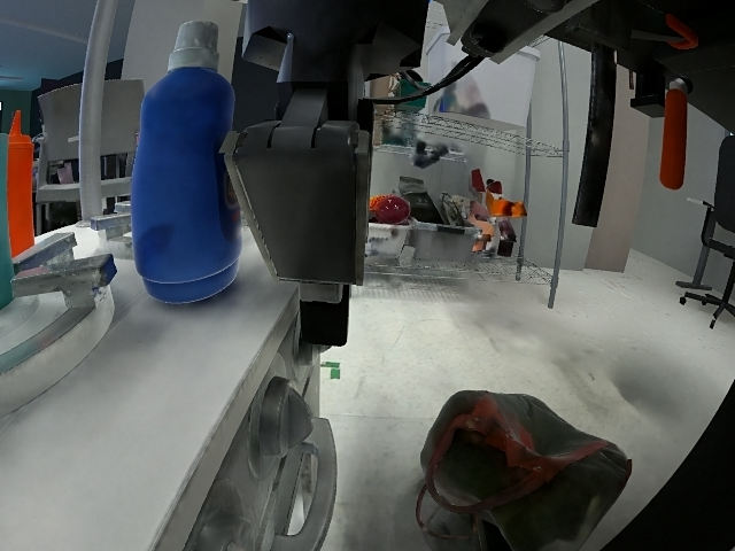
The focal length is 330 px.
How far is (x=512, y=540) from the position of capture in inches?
10.30

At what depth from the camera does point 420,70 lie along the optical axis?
1.48 meters

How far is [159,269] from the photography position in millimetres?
112

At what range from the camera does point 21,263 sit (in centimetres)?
9.0

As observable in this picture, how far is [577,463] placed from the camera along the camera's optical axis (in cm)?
31.4

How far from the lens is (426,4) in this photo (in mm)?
94

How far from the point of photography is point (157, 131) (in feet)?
0.34

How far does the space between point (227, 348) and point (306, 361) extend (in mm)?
96

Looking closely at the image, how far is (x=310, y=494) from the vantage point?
263 mm

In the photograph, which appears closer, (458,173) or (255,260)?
(255,260)

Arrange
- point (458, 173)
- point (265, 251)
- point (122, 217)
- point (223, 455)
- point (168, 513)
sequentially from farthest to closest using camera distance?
point (458, 173)
point (122, 217)
point (265, 251)
point (223, 455)
point (168, 513)

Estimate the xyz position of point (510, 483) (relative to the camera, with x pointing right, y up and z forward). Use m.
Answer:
(0.154, -0.224, 0.281)

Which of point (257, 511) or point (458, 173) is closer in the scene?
point (257, 511)

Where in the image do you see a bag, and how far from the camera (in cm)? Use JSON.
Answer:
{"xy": [574, 482], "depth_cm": 26.2}

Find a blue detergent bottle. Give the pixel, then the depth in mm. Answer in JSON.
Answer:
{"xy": [172, 154], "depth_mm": 104}

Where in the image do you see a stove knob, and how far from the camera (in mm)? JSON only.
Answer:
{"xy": [278, 420], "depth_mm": 119}

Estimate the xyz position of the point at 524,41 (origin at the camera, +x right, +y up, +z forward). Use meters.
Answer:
(0.081, 0.121, 0.127)

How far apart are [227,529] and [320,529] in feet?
0.32

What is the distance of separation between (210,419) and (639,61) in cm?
46.2

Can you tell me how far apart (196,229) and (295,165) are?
0.233ft
